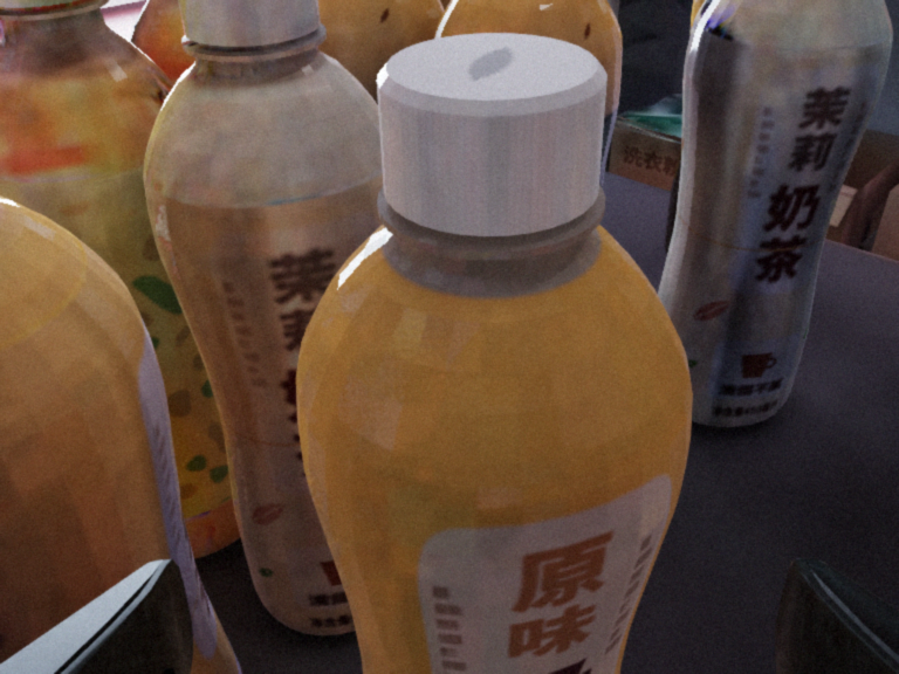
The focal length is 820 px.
How far ahead of the fingertips is the point at column 411, row 455, measured along the gripper's pointing direction? In cm, please. Return JSON.
=> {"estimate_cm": 2.0}
What's the approach-axis offset to the point at column 9, row 256 from the fingertips? In cm, please. Return JSON.
=> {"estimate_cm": 4.8}
Suppose you drive the end effector forward by 1.6 cm. Would you still come up short of the point at column 390, row 639? Return JSON.
=> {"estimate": true}
gripper has to go right for the point at column 390, row 639? Return JSON.
=> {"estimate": false}
